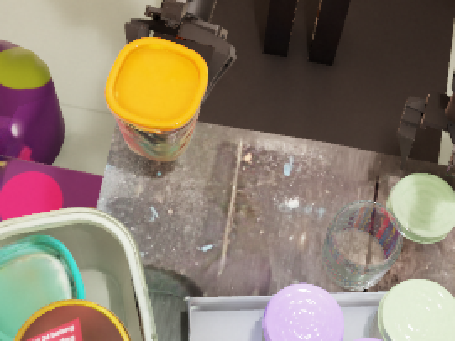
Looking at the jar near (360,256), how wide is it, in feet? 0.3
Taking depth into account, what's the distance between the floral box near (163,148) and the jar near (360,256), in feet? 1.0
